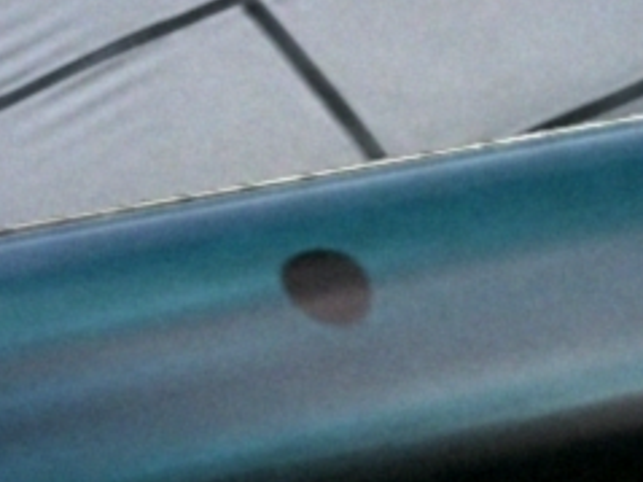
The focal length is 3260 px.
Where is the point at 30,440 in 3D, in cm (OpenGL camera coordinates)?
(-2.5, -1.7, -28.7)

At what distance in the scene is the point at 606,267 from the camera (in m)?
0.298

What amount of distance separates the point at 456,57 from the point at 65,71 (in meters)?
0.046

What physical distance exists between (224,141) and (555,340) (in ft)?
0.301

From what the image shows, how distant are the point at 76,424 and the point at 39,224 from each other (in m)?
0.063

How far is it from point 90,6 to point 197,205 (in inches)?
3.63

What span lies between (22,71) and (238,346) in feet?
0.343

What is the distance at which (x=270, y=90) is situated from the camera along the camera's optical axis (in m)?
0.383

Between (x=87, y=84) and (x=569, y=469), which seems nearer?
(x=569, y=469)

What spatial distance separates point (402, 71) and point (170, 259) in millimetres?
93

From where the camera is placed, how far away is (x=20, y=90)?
15.22 inches

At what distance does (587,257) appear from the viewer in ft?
0.980

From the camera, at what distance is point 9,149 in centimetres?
38.0

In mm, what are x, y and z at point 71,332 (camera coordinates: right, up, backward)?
(-22, -8, -293)

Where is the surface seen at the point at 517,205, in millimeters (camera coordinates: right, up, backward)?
(18, 3, -303)

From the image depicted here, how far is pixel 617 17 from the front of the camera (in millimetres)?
392

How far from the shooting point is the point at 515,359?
0.293m

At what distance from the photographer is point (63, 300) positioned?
0.968ft

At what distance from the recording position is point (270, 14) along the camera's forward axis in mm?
393
